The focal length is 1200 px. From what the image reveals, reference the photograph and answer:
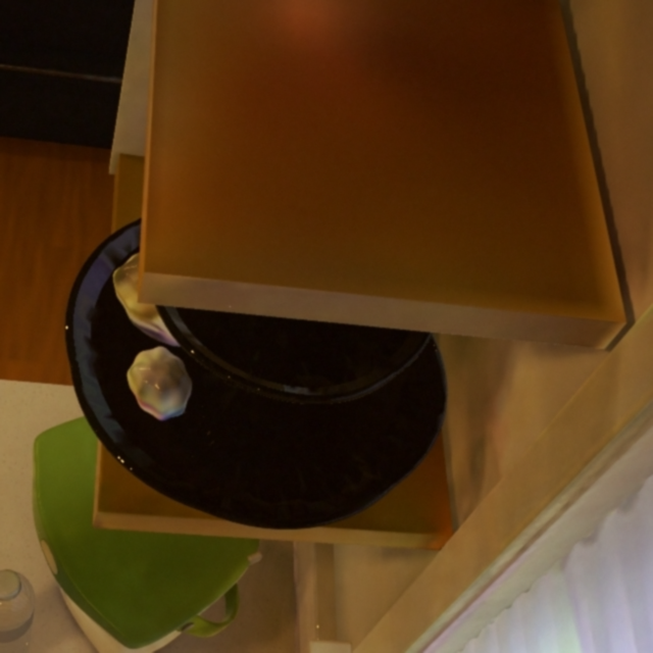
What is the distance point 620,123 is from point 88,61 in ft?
6.623

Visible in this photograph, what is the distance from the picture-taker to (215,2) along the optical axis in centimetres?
85.2

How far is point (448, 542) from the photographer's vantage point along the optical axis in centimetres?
106.1

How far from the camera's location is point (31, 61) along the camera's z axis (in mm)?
2659

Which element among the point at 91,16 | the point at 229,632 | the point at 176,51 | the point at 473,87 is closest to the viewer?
the point at 176,51

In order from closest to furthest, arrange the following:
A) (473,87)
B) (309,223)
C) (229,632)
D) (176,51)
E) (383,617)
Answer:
(309,223), (176,51), (473,87), (383,617), (229,632)

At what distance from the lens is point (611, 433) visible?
2.571 feet

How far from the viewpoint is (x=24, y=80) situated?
2705 mm

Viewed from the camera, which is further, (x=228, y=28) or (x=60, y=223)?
(x=60, y=223)

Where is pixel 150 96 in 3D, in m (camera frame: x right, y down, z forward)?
(-0.118, -0.154, 0.806)

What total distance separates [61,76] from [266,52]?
1.928 m

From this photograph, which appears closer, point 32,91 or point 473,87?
point 473,87

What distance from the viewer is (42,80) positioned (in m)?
2.709

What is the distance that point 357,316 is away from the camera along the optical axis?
2.507 feet

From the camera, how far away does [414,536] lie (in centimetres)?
106.1

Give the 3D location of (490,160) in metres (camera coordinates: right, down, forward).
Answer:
(0.114, -0.115, 0.833)

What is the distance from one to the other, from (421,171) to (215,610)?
0.875 metres

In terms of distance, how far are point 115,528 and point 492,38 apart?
20.01 inches

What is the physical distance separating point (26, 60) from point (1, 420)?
51.30 inches

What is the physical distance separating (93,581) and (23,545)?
0.261 m

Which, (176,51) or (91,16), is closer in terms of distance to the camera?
(176,51)

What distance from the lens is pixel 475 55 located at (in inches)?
34.97

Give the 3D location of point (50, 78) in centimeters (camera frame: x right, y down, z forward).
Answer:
(-62.2, -55.9, 270.6)
